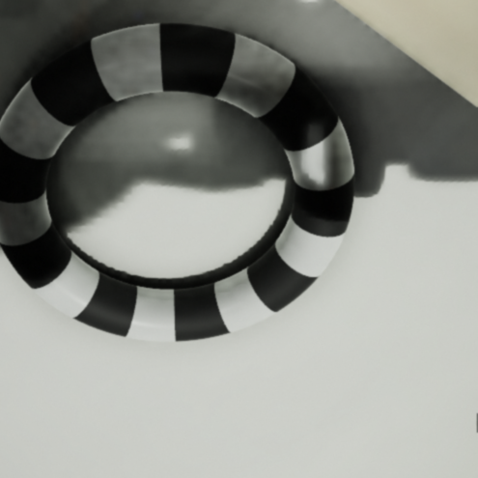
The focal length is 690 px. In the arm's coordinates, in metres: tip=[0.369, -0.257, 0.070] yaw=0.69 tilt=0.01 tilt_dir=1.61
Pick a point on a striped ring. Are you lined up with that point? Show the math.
Striped ring: at (18, 214)
Spot straight below the gripper: (174, 154)
Error right in the image ≈ -0.025 m
Error up in the image ≈ -0.007 m
Image right, in the arm's axes = (cos(yaw), sin(yaw)) = (cos(0.69), sin(0.69)) = (0.771, 0.637)
Image up, in the arm's axes = (-sin(yaw), cos(yaw)) = (-0.637, 0.771)
Move = error right · image right + error up · image up = -0.025 · (0.771, 0.637) + (-0.007) · (-0.637, 0.771) = (-0.015, -0.021) m
Target = tip + move = (0.369, -0.257) + (-0.015, -0.021) = (0.354, -0.278) m
Distance to move = √((-0.015)² + (-0.021)²) = 0.026 m
Lined up (within 0.02 m)? 0.026 ≥ 0.02, so no
